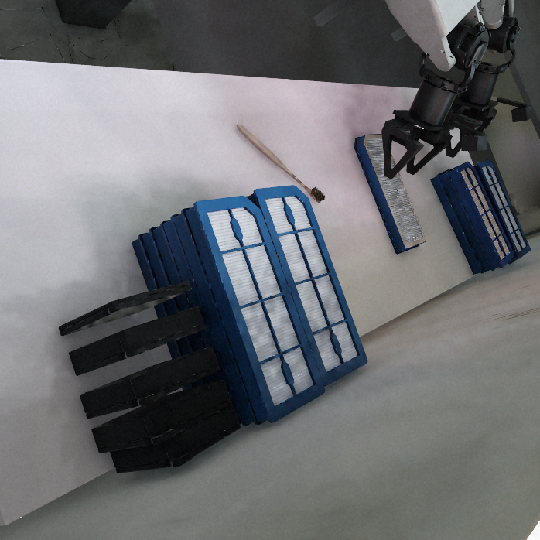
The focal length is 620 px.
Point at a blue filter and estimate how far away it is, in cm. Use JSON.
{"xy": [299, 254], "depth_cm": 65.0}
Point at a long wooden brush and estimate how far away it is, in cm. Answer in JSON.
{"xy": [264, 150], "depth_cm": 84.3}
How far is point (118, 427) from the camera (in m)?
0.51
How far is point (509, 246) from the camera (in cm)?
121.8
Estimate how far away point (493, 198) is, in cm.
124.2
